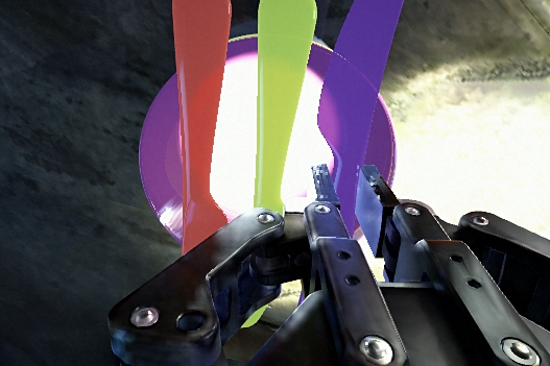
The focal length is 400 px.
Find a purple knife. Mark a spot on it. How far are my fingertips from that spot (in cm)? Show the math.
Where the fingertips would meet: pixel (339, 184), depth ≈ 17.1 cm
Purple knife: pixel (366, 52), depth ≈ 14.7 cm
Forward = object depth − fingertip depth = 14.7 − 17.1 = -2.4 cm
Right of the fingertips ≈ 0.5 cm
Down from the fingertips ≈ -5.0 cm
Total distance = √(forward² + right² + down²) = √((-2.4)² + 0.5² + (-5.0)²) = 5.6 cm
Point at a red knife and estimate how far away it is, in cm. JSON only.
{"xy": [200, 69], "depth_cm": 15.9}
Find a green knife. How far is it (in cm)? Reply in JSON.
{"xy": [290, 13], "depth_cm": 15.0}
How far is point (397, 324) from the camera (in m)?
0.084
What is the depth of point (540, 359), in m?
0.070
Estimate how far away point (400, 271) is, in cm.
11.8
